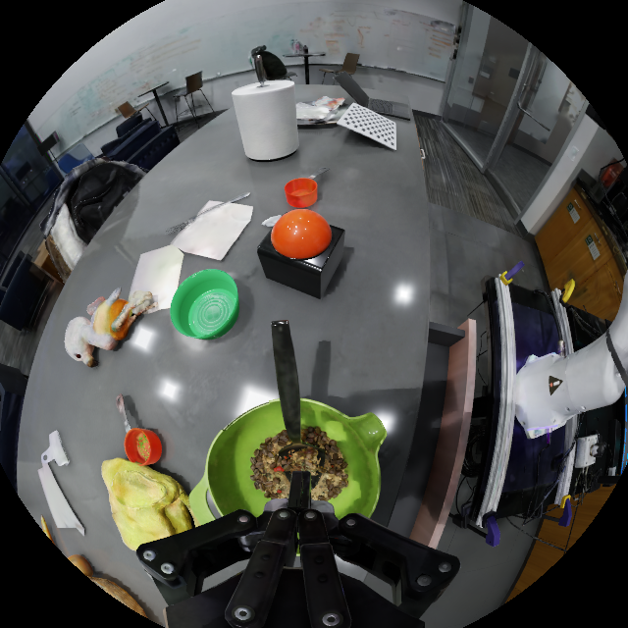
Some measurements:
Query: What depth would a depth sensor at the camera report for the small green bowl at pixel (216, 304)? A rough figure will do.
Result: About 15 inches.
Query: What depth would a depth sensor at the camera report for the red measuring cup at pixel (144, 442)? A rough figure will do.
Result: About 11 inches.
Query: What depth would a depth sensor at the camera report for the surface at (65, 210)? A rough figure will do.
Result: About 18 inches.
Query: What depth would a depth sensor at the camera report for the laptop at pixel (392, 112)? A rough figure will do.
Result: About 30 inches.
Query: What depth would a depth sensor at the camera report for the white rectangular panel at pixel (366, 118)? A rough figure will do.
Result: About 26 inches.
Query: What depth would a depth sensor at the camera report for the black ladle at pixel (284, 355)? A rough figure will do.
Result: About 9 inches.
